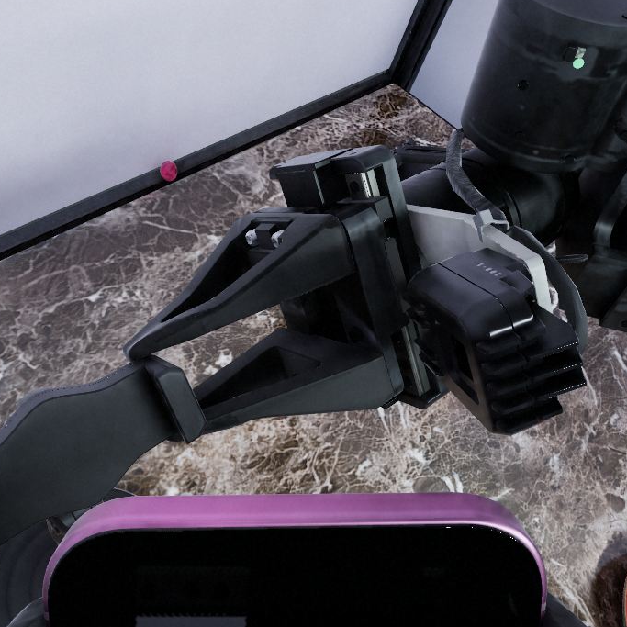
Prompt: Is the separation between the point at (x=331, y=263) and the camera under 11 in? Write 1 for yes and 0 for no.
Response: 1

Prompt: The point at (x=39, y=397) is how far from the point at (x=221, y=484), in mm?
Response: Approximately 247 mm

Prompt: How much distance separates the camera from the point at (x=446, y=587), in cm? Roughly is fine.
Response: Approximately 8 cm

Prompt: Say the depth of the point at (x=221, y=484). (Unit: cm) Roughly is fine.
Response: Approximately 40 cm

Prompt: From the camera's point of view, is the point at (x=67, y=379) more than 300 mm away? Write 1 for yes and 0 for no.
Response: 1

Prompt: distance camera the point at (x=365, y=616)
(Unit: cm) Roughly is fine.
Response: Approximately 9 cm

